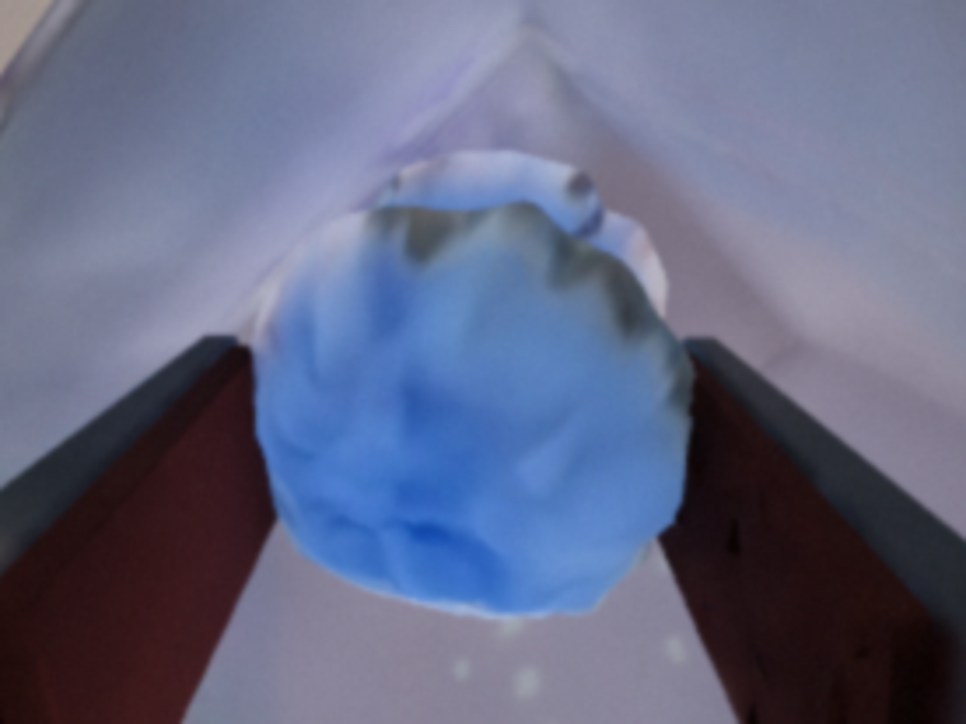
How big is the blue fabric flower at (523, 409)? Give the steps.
Actual size ≈ 4.3 cm
Endpoints: (255, 422), (692, 401)
Size in pixels = √((692 - 255)² + (422 - 401)²) = 438 px
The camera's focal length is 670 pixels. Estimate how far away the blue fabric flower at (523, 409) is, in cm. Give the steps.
Depth = focal length · actual size / size in pixels = 670 · 4.3 / 438 = 6.6 cm
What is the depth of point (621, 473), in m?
0.063
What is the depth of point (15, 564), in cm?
3.7
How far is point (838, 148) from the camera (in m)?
0.063
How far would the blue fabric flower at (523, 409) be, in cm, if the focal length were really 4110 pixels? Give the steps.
Depth = focal length · actual size / size in pixels = 4110 · 4.3 / 438 = 40.3 cm
